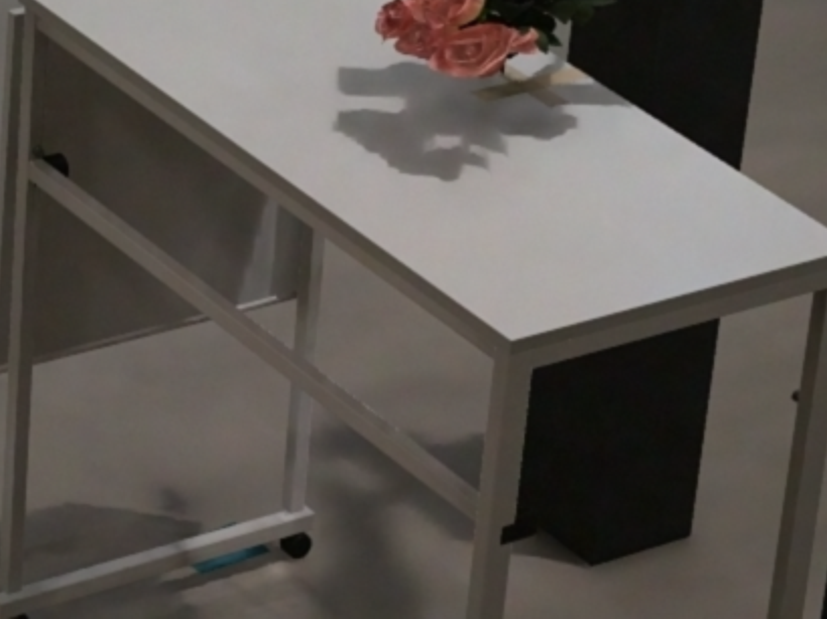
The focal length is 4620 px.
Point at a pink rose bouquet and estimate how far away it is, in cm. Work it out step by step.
Location: (446, 25)
Edges: (375, 21), (588, 21)
Size in the image = 588 - 375 = 213 px
Actual size ≈ 20.4 cm
Distance = focal length · actual size / size in the image = 4620 · 20.4 / 213 = 442.5 cm
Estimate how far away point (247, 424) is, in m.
5.283
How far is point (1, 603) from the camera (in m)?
4.789
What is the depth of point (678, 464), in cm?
507.7
